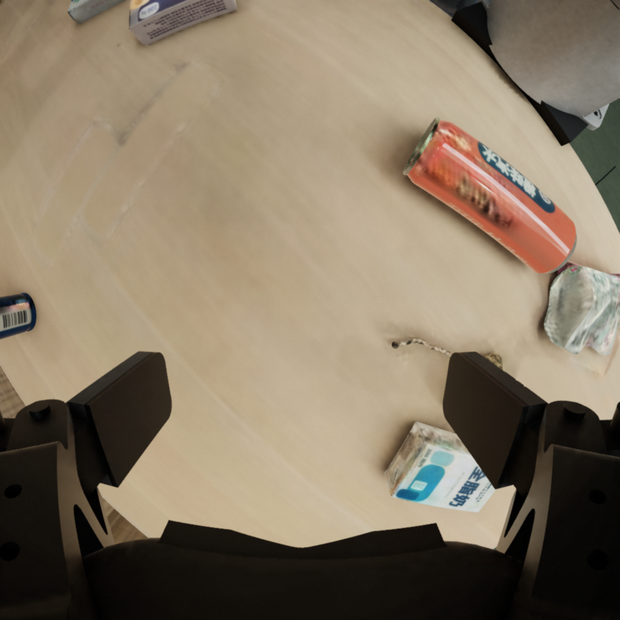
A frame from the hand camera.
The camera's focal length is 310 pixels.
Operator: Distance between the crumpled packet @ (x=577, y=298) and the orange red can @ (x=496, y=185) please
Answer in centimeters. Number only.
Robot: 14.0
Operator: What distance is the crumpled packet @ (x=577, y=298) from the camera at, in centimeters? Number only.
Robot: 20.9
Operator: Please give distance of the surface at (x=431, y=196) from the surface at (x=43, y=92). Answer in centimeters. Number only.
Robot: 48.0
Operator: Find out if the orange red can @ (x=496, y=185) is farther than 30 cm from the camera
Robot: no
